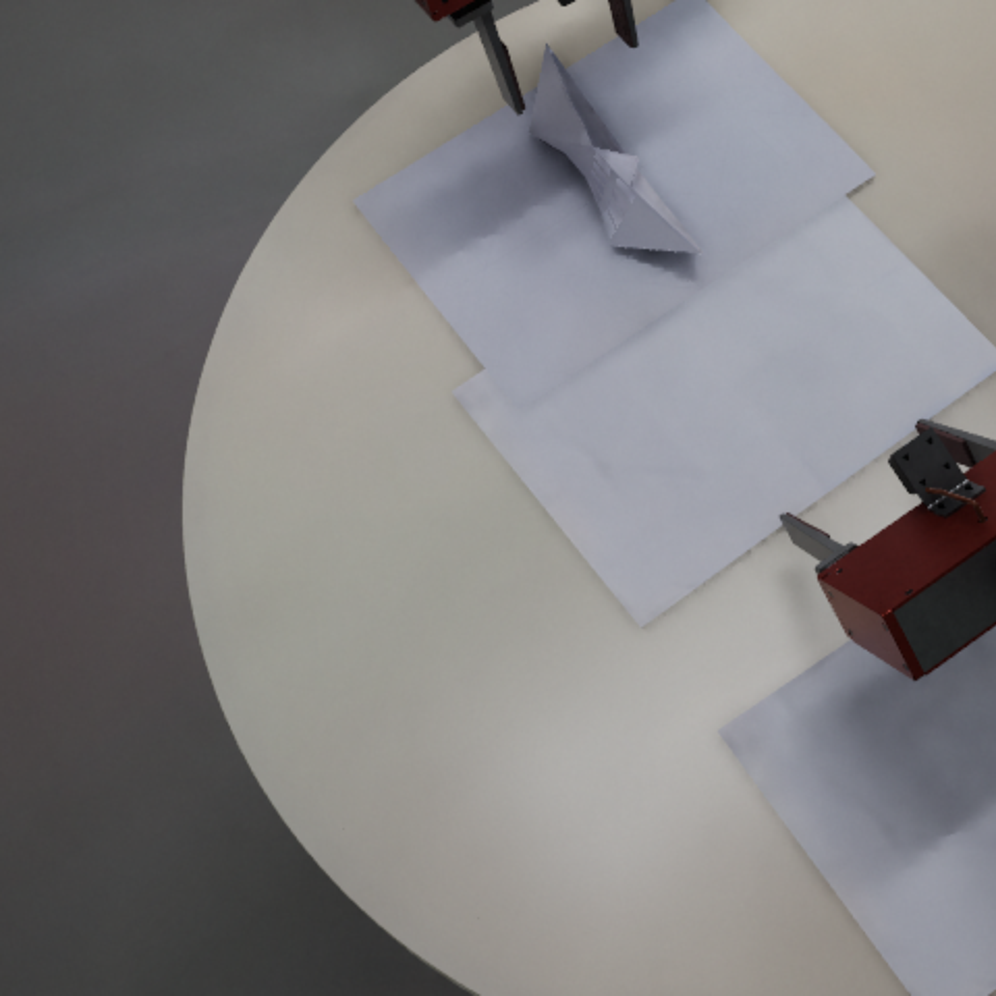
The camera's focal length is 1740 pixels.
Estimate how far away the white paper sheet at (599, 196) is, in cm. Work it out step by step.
Actual size ≈ 28.8 cm
Endpoints: (436, 305), (779, 78)
Apparent size = √((779 − 436)² + (305 − 78)²) = 411 px
Depth = focal length × actual size / apparent size = 1740 × 28.8 / 411 = 121.9 cm
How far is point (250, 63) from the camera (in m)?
2.121
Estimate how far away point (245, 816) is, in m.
1.724
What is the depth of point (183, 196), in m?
2.045
